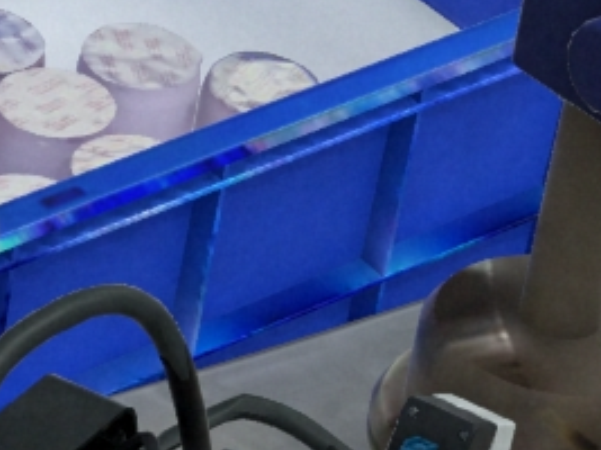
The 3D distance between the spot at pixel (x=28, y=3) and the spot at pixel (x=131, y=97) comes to 17 cm.
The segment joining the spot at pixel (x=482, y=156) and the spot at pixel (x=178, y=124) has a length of 22 cm.
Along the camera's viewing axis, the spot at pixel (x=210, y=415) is 172 cm out.
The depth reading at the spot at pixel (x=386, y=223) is 223 cm.
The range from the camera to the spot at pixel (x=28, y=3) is 257 cm.
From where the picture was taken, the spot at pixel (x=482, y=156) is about 228 cm away.
